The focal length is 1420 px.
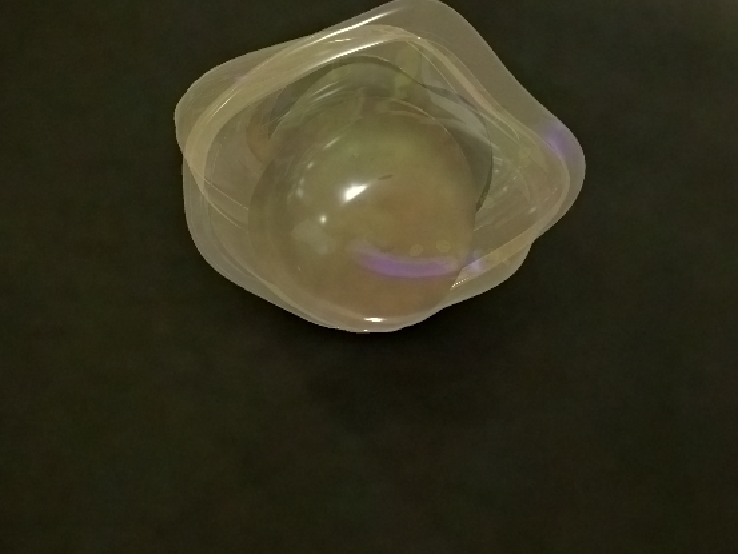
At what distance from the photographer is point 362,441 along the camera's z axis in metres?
0.171

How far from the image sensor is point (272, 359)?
0.569 ft

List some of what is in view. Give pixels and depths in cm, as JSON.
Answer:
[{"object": "clear packet", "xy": [381, 130], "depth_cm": 15.0}]

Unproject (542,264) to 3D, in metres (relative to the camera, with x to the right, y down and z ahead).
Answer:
(0.022, -0.002, 0.182)

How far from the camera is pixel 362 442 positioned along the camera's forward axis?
0.560 ft

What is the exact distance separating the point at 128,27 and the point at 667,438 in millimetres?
88

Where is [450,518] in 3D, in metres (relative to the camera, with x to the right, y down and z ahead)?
(0.010, 0.028, 0.168)

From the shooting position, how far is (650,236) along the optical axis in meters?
0.185

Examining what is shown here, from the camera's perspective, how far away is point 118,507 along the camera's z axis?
0.540ft

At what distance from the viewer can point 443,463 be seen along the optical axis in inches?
6.72

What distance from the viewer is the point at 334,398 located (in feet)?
0.565

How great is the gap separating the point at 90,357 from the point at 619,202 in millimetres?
71

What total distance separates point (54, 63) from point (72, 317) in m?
0.036

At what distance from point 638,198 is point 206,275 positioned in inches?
2.26

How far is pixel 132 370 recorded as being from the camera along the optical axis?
171mm
